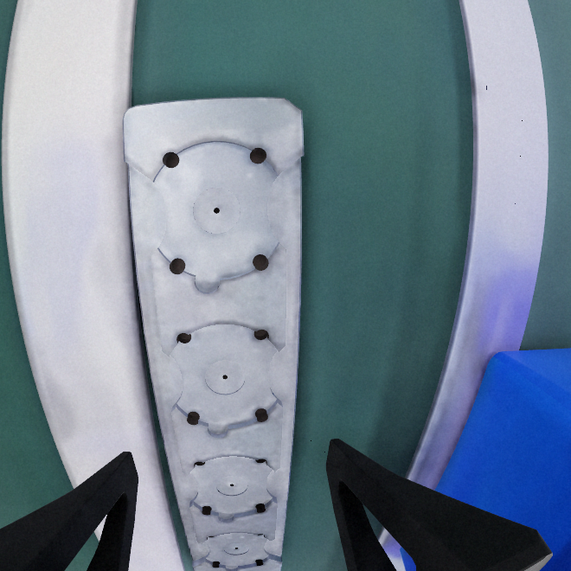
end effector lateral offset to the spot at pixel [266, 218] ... right: 10 mm
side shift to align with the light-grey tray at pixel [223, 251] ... left: 1 mm
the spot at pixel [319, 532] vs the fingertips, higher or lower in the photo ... lower
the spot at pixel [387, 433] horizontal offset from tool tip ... right: 68 mm
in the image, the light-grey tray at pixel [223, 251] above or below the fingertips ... above
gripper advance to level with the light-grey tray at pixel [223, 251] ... 6 mm
